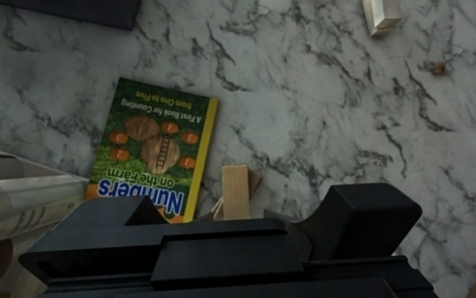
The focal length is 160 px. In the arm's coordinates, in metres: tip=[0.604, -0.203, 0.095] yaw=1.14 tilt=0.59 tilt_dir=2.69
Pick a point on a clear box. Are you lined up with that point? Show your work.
Clear box: at (10, 169)
Going straight down, the gripper lands at: (238, 210)
Offset right in the picture: about -0.232 m
Offset up in the picture: about 0.054 m
Picture right, in the arm's axes = (cos(yaw), sin(yaw)) = (cos(1.14), sin(1.14)) = (0.418, 0.909)
Picture up, in the arm's axes = (-sin(yaw), cos(yaw)) = (-0.909, 0.418)
Move = offset right * picture right + offset up * picture up = -0.232 * (0.418, 0.909) + 0.054 * (-0.909, 0.418) = (-0.146, -0.188) m
New position = tip + move = (0.604, -0.203) + (-0.146, -0.188) = (0.458, -0.391) m
Length of the move = sqrt((-0.146)^2 + (-0.188)^2) = 0.238 m
Lined up (within 0.02 m)? 0.238 >= 0.02, so no
